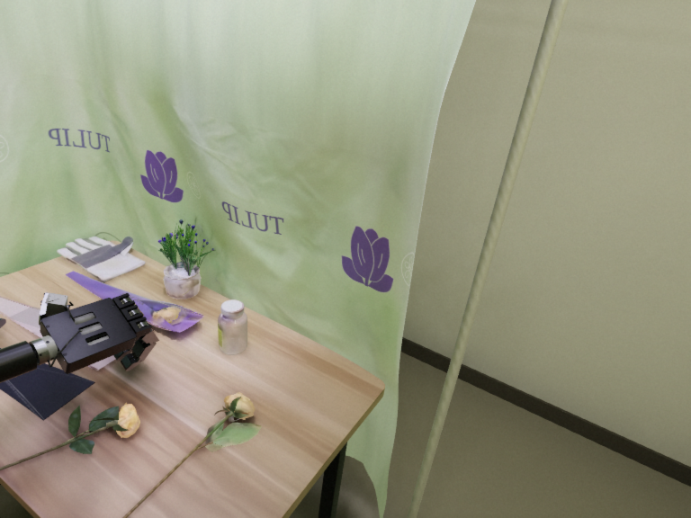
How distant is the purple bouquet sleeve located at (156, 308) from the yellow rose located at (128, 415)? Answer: Roughly 33 cm.
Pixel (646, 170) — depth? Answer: Roughly 149 cm.
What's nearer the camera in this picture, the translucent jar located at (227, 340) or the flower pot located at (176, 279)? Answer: The translucent jar.
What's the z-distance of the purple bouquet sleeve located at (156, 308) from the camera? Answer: Roughly 110 cm.
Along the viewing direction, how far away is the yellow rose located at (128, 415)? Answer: Roughly 83 cm.
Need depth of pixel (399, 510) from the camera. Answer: Roughly 155 cm.
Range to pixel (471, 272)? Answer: Roughly 194 cm.
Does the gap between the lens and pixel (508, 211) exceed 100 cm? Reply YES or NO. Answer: YES.
